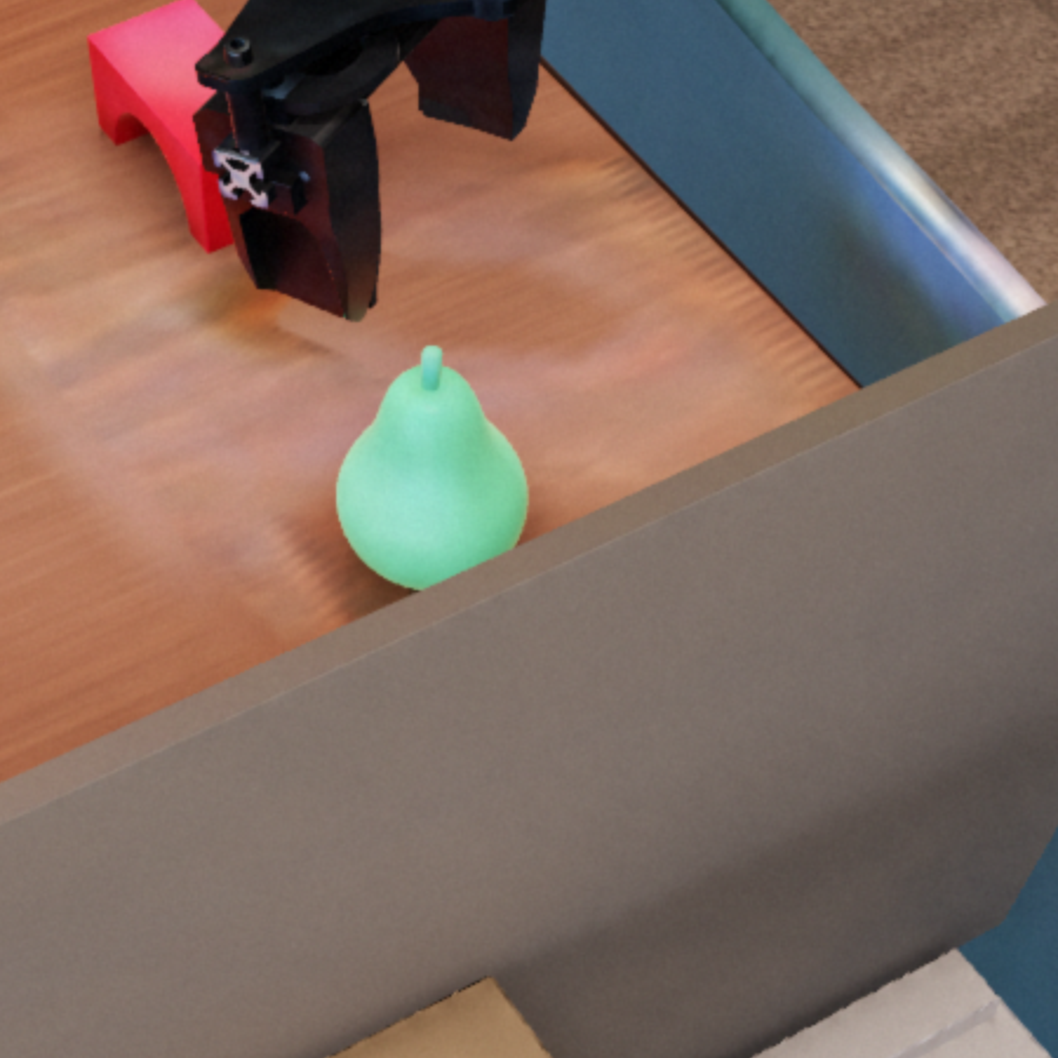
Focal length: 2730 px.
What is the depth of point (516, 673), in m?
0.406
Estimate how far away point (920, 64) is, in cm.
178.5
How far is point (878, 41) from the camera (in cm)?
180.2
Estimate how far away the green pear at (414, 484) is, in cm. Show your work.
True size: about 3.9 cm
Edges: (345, 533), (496, 429)
Apparent size = sqrt((496 - 345)^2 + (533 - 429)^2) = 183 px
Distance from the camera = focal length * true size / apparent size = 2730 * 3.9 / 183 = 58.2 cm
